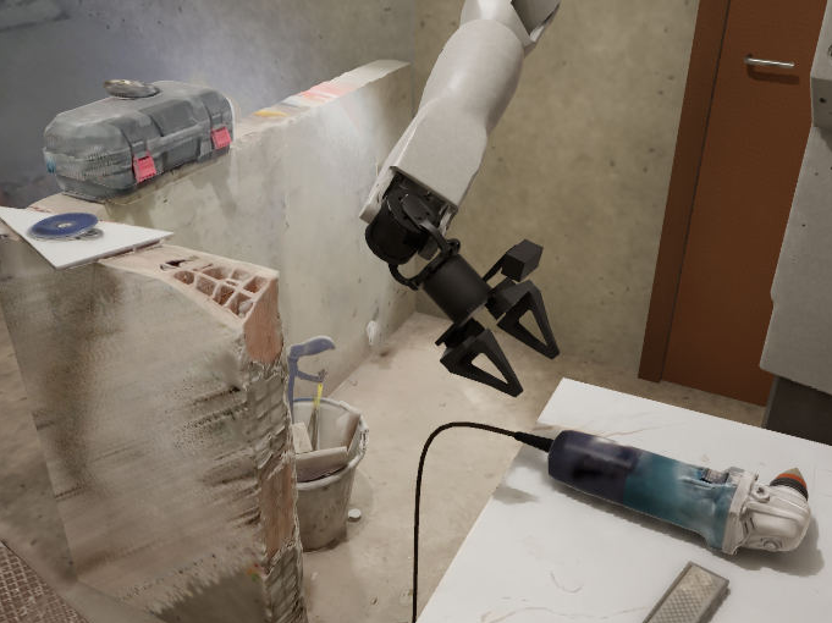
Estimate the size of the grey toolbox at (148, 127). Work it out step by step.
Physical size ≈ 37.7 cm
Endpoints: (51, 173), (222, 94)
Size in pixels = √((222 - 51)² + (173 - 94)²) = 188 px
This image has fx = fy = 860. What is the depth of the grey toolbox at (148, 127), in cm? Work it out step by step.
Depth = focal length · physical size / size in pixels = 860 · 37.7 / 188 = 172.5 cm
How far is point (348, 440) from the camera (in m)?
2.06
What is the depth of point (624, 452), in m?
0.91
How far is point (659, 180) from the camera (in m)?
2.43
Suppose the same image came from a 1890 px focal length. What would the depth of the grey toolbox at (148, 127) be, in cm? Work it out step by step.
Depth = focal length · physical size / size in pixels = 1890 · 37.7 / 188 = 379.0 cm
